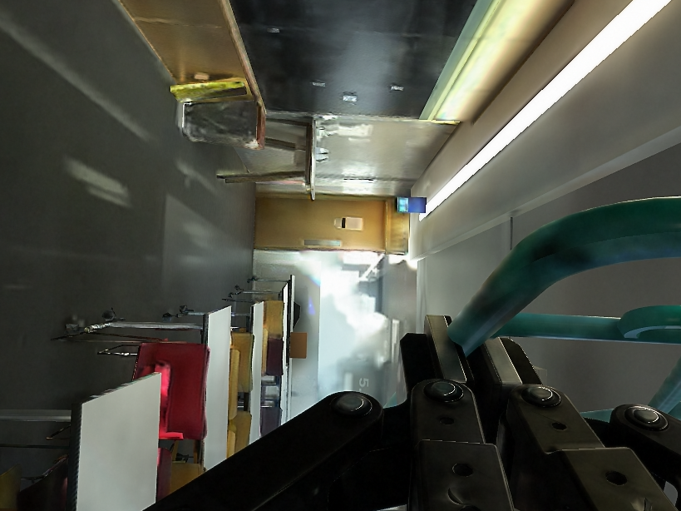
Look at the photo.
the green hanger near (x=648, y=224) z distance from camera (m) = 0.081
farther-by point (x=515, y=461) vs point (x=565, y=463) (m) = 0.022
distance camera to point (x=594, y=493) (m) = 0.085
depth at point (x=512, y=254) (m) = 0.099
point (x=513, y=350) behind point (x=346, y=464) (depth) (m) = 0.046
